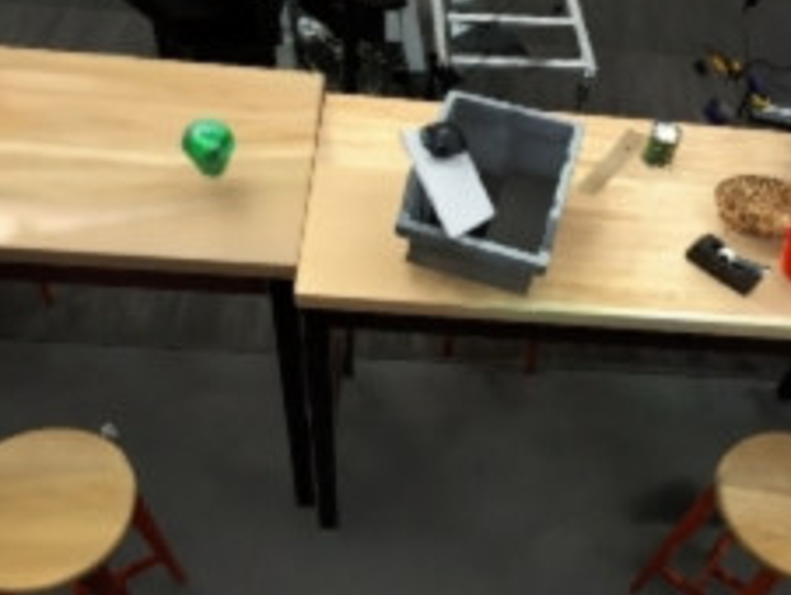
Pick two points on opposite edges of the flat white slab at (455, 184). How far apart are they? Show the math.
Real span ≈ 20.1 cm
Endpoints: (426, 126), (475, 225)
Span in the image = √((475 − 426)² + (225 − 126)²) = 110 px
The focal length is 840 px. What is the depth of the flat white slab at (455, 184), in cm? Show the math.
Distance = focal length × real span ÷ span in the image = 840 × 20.1 ÷ 110 = 153.5 cm
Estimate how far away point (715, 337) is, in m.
1.65
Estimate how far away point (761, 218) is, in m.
1.77
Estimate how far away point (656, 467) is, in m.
2.57
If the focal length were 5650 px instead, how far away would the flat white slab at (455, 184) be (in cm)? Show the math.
Distance = focal length × real span ÷ span in the image = 5650 × 20.1 ÷ 110 = 1032.4 cm
